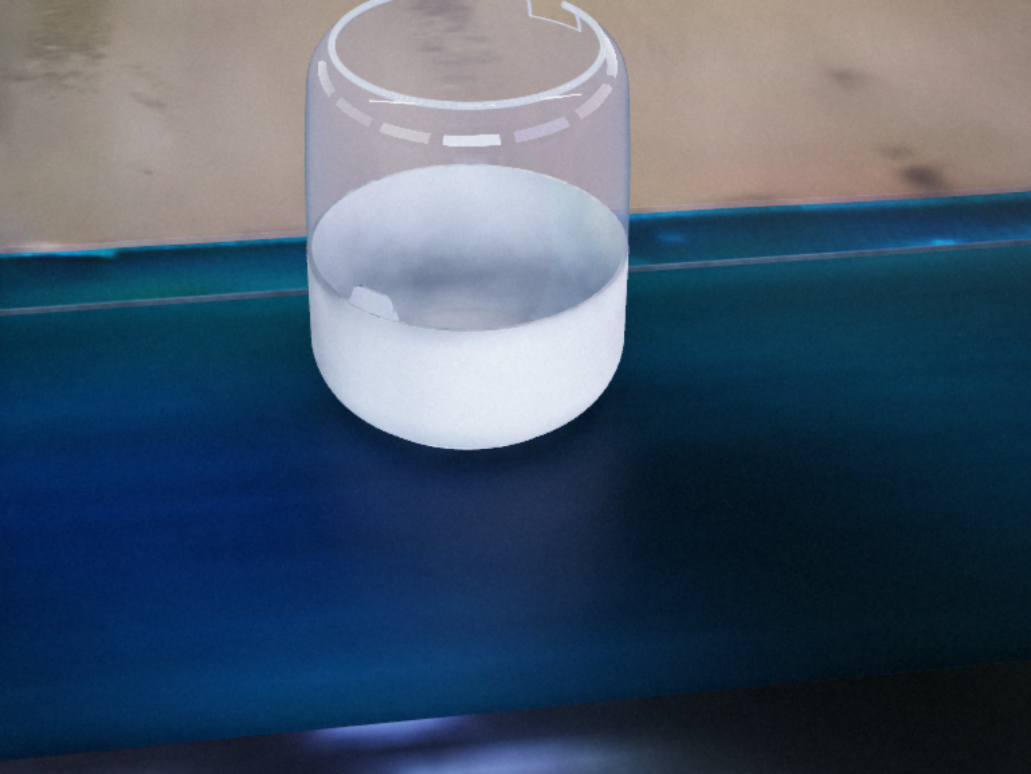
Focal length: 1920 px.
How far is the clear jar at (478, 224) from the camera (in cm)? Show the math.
Actual size ≈ 15.8 cm
Endpoints: (306, 224), (627, 224)
Size in the image = 627 - 306 = 321 px
Distance from the camera = focal length · actual size / size in the image = 1920 · 15.8 / 321 = 94.5 cm
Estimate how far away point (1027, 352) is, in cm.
106.5
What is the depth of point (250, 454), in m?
0.980
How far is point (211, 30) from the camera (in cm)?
136.7
